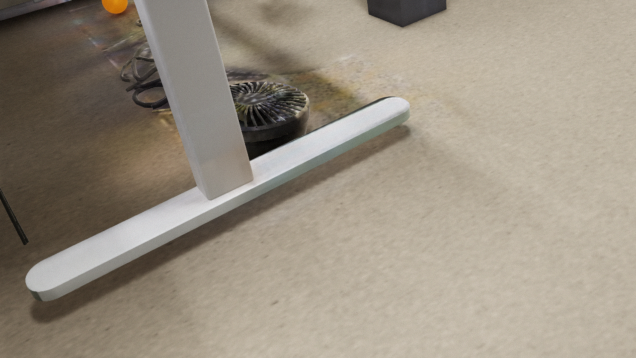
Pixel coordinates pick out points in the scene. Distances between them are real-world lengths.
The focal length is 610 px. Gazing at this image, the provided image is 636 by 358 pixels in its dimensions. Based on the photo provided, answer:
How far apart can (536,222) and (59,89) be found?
1180mm

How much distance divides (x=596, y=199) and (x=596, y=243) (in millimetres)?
93

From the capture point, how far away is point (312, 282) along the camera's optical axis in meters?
0.821

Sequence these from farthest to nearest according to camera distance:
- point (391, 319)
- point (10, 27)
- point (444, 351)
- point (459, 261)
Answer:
point (10, 27) > point (459, 261) > point (391, 319) > point (444, 351)

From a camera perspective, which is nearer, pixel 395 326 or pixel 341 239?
pixel 395 326

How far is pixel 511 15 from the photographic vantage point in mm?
1426

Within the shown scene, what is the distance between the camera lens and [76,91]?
1.468 meters

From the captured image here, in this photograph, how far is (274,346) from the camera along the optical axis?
29.23 inches

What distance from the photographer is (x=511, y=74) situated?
1.199m

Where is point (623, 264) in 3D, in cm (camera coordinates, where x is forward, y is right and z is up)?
(76.0, 38.4, -10.8)

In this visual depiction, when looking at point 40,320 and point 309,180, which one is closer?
point 40,320

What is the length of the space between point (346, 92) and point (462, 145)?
1.032 feet

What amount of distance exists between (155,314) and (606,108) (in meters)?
0.816

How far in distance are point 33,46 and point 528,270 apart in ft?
5.178

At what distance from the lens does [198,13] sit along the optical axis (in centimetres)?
77.4

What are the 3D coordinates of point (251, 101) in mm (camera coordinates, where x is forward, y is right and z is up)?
(1085, -120, 139)

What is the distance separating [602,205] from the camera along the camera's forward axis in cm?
85.4

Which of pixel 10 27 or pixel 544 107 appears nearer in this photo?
pixel 544 107

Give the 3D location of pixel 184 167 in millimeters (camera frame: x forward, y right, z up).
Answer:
(1109, -245, 20)

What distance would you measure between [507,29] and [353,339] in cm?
91.7

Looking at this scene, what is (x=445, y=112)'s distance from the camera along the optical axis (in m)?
1.123

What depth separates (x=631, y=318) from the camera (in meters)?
0.694

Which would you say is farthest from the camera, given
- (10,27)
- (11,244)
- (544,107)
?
(10,27)
